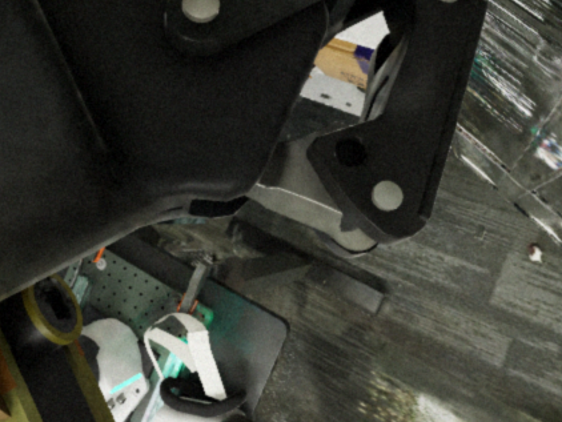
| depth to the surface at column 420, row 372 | 1.90 metres |
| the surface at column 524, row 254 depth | 1.80 metres |
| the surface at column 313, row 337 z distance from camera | 2.02 metres |
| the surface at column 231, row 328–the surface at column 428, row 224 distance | 1.10 metres |
